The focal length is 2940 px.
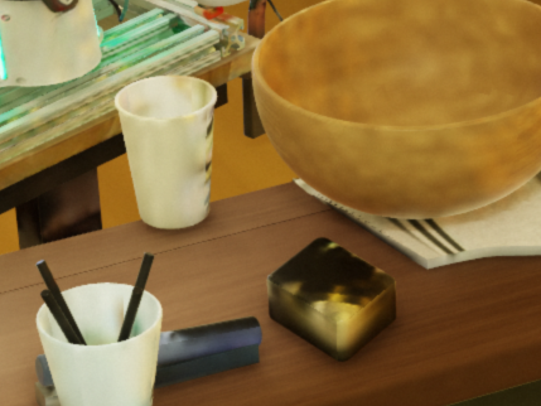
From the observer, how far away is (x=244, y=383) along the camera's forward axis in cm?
229.2

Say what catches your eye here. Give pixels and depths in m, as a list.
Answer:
- wooden bowl (339, 78): 2.599 m
- thin black sticks (66, 317): 2.200 m
- white cup (177, 175): 2.486 m

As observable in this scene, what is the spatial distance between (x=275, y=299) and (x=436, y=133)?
0.186 meters

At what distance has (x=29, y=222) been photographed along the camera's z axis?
3500 millimetres

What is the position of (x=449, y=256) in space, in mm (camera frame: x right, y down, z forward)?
(148, 44, 2437)

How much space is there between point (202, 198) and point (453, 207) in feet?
0.741

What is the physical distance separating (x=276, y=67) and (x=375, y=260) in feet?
0.674

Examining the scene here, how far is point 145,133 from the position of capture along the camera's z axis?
2465mm

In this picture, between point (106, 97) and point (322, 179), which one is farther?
point (106, 97)

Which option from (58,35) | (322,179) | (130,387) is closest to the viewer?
(130,387)

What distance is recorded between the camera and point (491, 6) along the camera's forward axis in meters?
2.586

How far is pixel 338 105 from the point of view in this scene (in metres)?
2.591

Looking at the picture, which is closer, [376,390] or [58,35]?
[376,390]

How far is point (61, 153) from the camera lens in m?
3.408

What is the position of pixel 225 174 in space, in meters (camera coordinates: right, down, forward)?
(-0.075, -0.047, 4.870)

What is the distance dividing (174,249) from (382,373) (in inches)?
10.72

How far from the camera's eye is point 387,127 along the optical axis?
7.756 ft

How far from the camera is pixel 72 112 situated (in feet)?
11.252
